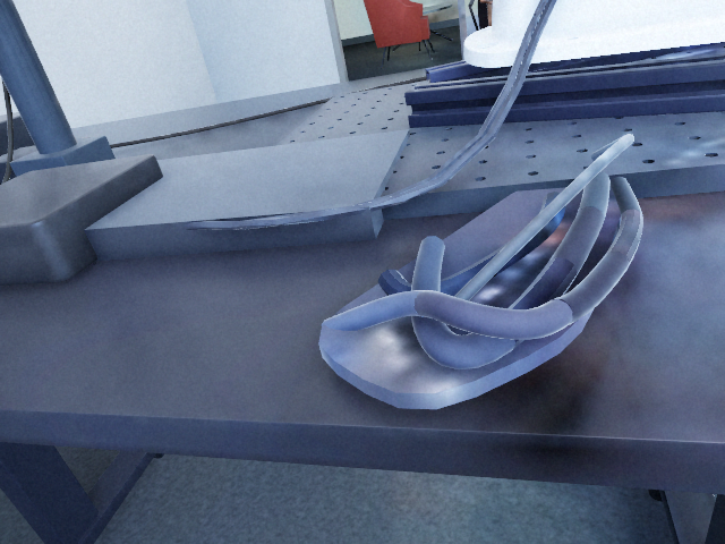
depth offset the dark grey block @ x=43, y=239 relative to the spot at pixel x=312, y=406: 112 millimetres
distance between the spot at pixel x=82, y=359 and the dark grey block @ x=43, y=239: 97 millimetres
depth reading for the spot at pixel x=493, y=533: 894 millimetres
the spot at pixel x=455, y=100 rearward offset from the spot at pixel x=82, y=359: 133 millimetres
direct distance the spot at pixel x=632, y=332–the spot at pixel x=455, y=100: 229 millimetres
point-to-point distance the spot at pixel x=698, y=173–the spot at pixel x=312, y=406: 195 millimetres
